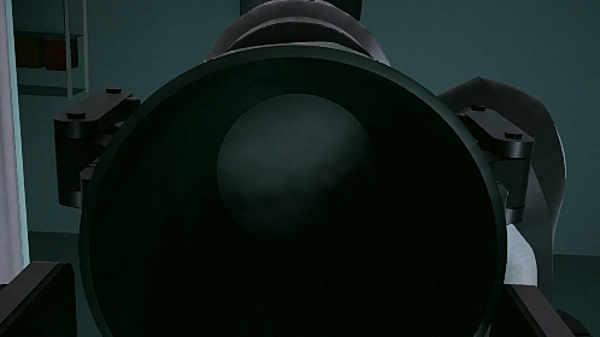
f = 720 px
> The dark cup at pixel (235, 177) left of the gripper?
Yep
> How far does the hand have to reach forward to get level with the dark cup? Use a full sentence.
The fingertips would draw level with the dark cup after a forward move of 45 mm.
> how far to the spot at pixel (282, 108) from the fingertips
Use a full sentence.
The straight-line distance between the gripper tips and the spot at pixel (282, 108) is 57 mm.
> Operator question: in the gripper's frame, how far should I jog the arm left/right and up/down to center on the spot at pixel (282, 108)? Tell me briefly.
Shift 2 mm left and 35 mm up.
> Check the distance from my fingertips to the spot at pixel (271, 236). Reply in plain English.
Straight-line range from the fingertips to the spot at pixel (271, 236): 46 mm.
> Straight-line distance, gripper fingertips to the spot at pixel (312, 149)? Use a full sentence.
From the fingertips, the distance to the spot at pixel (312, 149) comes to 52 mm.
